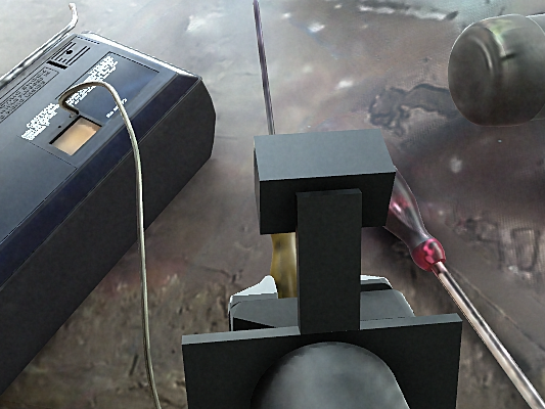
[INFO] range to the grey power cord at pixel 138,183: 13.5 inches
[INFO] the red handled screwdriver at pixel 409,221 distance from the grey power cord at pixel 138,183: 6.9 inches
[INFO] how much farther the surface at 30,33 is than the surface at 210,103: 5.5 inches
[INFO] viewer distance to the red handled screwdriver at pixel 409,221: 15.7 inches
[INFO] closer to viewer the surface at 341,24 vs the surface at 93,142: the surface at 93,142
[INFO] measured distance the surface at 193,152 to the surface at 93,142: 3.8 inches
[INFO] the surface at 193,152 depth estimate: 18.0 inches
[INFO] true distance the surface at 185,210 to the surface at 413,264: 6.6 inches
